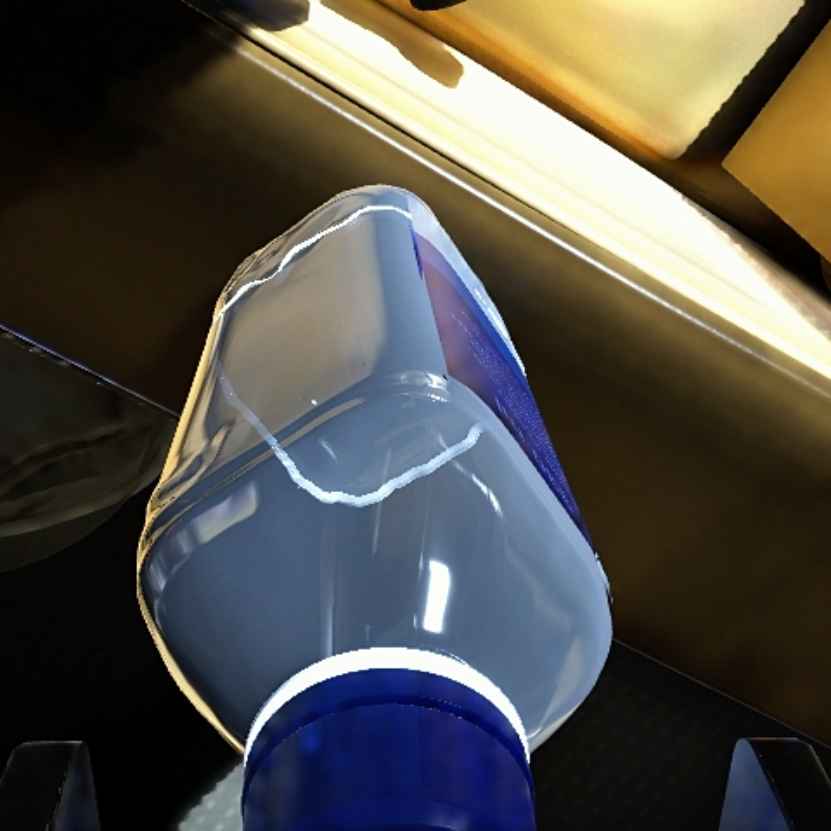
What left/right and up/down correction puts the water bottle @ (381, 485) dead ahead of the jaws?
0.002 meters left, then 0.021 meters up.
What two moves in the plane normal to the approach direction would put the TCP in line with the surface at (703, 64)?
0.151 meters right, then 0.024 meters up.
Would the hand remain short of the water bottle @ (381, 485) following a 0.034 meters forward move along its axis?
No.
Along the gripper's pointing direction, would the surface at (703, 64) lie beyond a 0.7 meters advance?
No.
